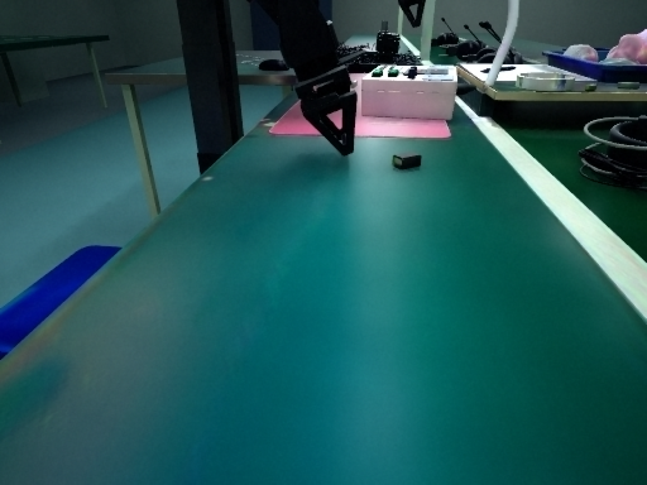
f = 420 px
Let me check the distance from the white curved tube at (498, 62) to the black headset at (629, 154). Round it.
13 inches.
So how far is the flat rectangular board at (581, 95) from point (364, 143)? Round it.
15 inches.
Measure the white electronic box at (430, 91) to the round white ring at (535, 85), straight line. Round it.
7 inches.
